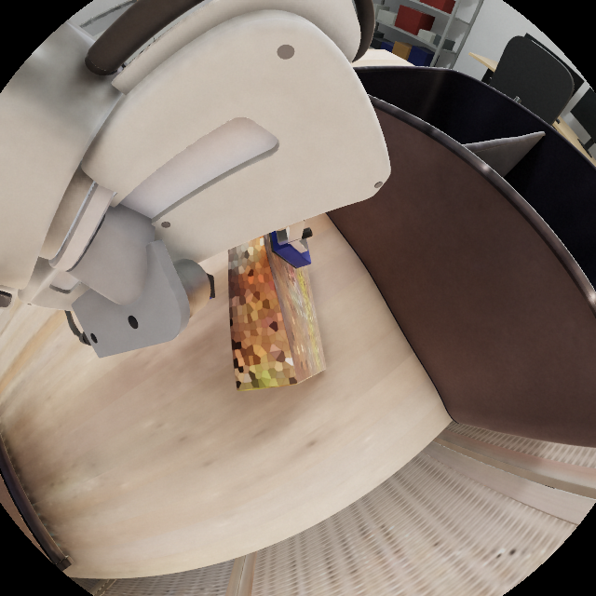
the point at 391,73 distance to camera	19 centimetres
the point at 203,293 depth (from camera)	10 centimetres
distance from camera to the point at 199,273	10 centimetres
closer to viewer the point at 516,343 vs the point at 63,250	The point at 63,250
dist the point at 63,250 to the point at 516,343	22 centimetres
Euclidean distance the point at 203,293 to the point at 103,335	6 centimetres
